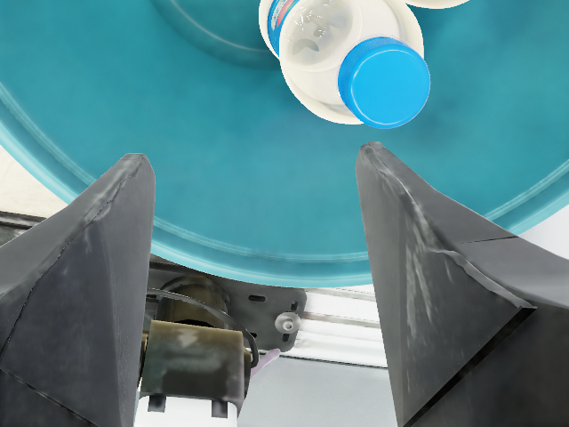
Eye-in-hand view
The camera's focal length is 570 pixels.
Prompt: Point [256, 318] is how far from point [177, 367]?
1. 23.2 cm
2. 35.0 cm
3. 15.4 cm
4. 52.7 cm
Response: 3

Prompt: Point [115, 195] is how far from point [87, 100]?
1. 5.2 cm
2. 11.3 cm
3. 24.6 cm
Response: 2

Prompt: Point [196, 330] is how far from point [276, 347]?
1. 15.2 cm
2. 31.7 cm
3. 136.5 cm
4. 65.7 cm
Response: 1

Prompt: From this vantage point, how far off is point [276, 347]?
1. 26.3 cm
2. 53.1 cm
3. 107.3 cm
Response: 2

Prompt: Identify the one closer to the camera: point [115, 195] or point [196, 330].
1. point [115, 195]
2. point [196, 330]
Response: 1

